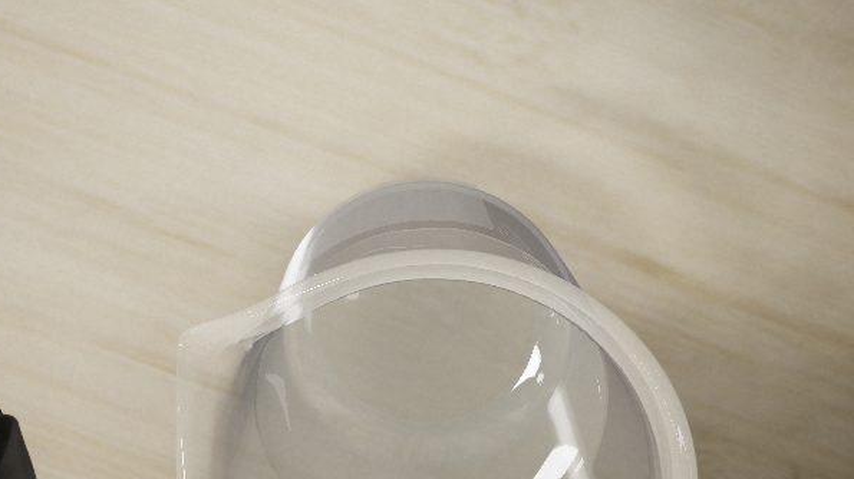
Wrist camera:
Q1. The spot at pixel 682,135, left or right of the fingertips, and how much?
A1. The left/right displacement of the spot at pixel 682,135 relative to the tool tip is 0.034 m to the right.

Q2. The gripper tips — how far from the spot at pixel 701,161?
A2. Straight-line range from the fingertips to the spot at pixel 701,161: 0.069 m.

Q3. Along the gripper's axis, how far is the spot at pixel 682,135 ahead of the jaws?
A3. Moving straight along its axis, the tool tip reaches the level of the spot at pixel 682,135 after 0.060 m.

